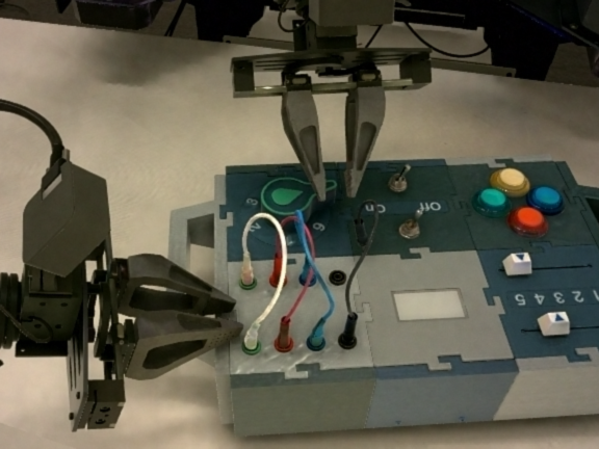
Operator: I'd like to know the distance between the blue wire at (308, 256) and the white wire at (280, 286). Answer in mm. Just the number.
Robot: 27
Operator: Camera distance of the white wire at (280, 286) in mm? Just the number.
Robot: 424
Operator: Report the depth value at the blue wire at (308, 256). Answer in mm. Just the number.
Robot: 419
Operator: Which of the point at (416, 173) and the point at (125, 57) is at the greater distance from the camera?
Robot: point at (125, 57)
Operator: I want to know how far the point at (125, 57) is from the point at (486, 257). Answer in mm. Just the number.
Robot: 547
